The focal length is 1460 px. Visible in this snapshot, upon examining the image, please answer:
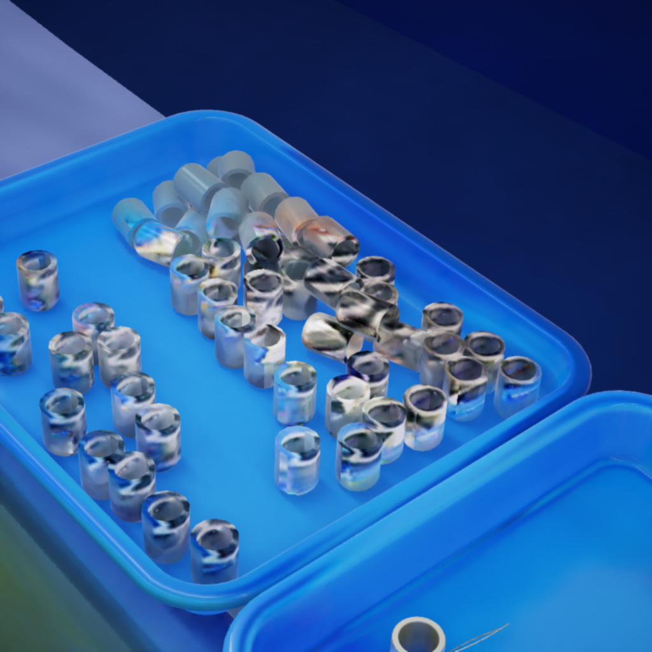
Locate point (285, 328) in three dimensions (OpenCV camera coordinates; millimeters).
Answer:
(-25, 1, 917)

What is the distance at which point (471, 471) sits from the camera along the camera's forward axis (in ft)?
2.460

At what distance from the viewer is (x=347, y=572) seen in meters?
0.703

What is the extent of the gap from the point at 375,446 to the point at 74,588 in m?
0.176

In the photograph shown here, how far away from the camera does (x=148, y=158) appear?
3.376 ft

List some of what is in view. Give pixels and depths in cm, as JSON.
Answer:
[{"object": "cylinder", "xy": [294, 383], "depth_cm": 85.1}]

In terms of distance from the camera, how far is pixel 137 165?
1.025 meters

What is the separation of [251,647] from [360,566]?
2.83 inches

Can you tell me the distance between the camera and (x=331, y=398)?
821 mm

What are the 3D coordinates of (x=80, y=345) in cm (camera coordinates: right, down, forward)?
(-14.4, 1.1, 85.8)

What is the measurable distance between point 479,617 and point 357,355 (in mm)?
190

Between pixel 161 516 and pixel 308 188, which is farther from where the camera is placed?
pixel 308 188

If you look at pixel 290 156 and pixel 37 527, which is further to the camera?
pixel 290 156

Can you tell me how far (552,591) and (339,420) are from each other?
162 mm

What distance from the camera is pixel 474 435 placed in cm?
84.7

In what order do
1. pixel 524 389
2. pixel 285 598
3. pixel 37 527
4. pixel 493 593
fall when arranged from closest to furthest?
pixel 285 598
pixel 493 593
pixel 37 527
pixel 524 389

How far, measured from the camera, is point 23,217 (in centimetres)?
97.8

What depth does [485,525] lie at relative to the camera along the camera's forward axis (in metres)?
0.756
